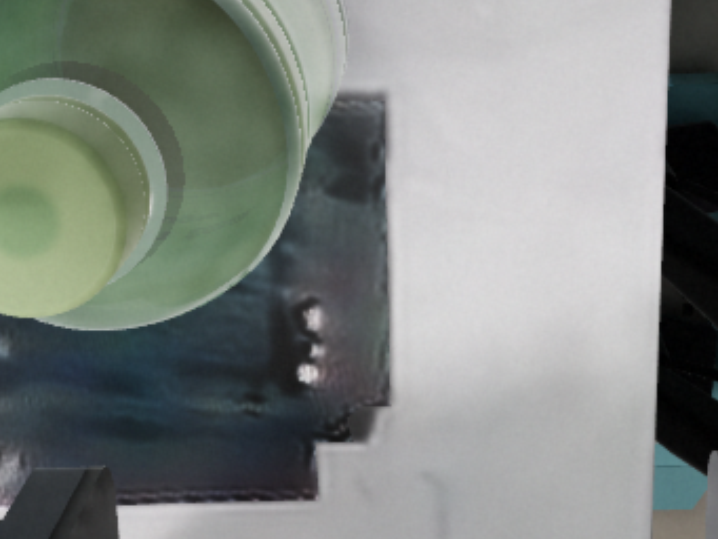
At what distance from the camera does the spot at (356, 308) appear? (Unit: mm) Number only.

452

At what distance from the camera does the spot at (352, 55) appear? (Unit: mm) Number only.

433

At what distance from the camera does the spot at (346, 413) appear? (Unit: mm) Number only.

461

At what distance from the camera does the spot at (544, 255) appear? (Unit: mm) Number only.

445

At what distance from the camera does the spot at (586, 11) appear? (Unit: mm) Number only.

427

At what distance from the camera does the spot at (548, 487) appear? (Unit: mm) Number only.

464

